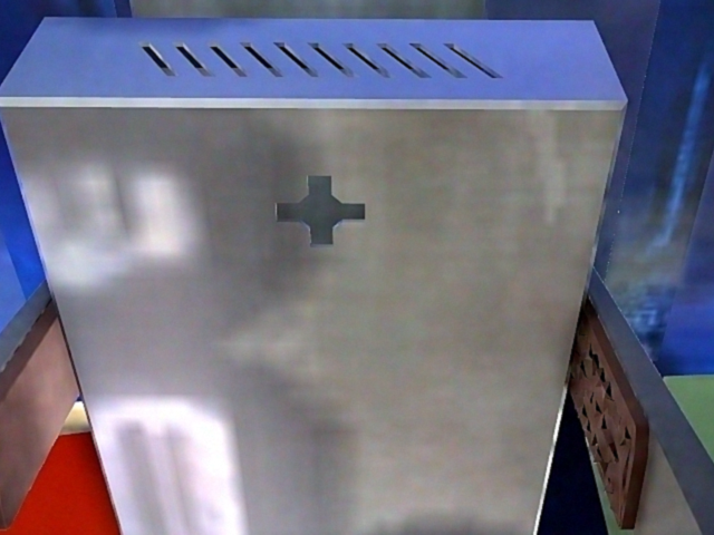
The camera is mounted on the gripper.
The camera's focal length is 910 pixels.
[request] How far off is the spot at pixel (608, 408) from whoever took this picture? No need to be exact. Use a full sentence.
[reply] The estimated depth of the spot at pixel (608, 408) from the camera is 14cm.
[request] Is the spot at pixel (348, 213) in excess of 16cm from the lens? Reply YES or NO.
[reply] YES
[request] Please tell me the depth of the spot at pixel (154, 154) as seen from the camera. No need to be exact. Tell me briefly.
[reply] The spot at pixel (154, 154) is at a depth of 14cm.
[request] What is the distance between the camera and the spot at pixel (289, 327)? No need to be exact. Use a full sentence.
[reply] The camera sees the spot at pixel (289, 327) at a depth of 16cm.
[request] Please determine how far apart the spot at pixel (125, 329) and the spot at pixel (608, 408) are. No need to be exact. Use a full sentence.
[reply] In the real scene, the spot at pixel (125, 329) and the spot at pixel (608, 408) are separated by 8cm, point to point.
